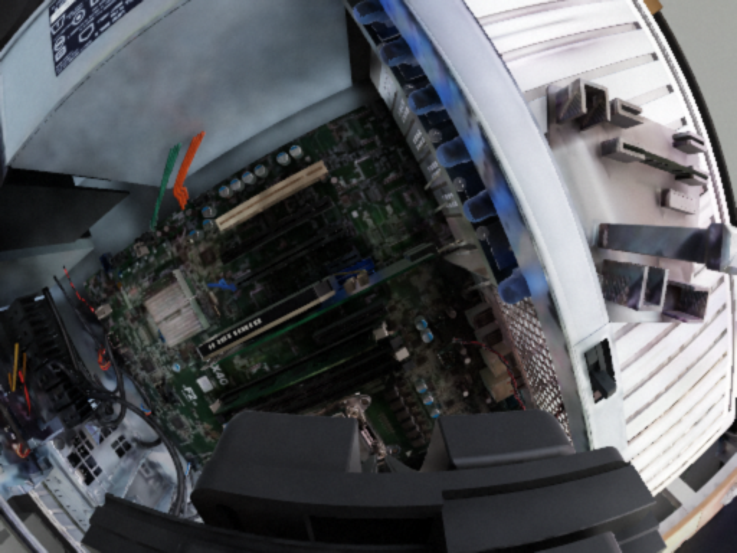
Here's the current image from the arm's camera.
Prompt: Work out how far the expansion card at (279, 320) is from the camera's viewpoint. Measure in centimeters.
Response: ~17.7 centimeters.

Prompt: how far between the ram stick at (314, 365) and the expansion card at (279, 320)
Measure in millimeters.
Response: ~66 millimeters.

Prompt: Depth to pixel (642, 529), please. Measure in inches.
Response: ~1.1 inches.

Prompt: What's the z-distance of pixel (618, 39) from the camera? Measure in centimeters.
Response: ~23.3 centimeters.

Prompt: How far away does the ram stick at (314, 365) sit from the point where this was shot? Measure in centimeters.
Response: ~23.0 centimeters.

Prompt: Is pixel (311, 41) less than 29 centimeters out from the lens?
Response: Yep.

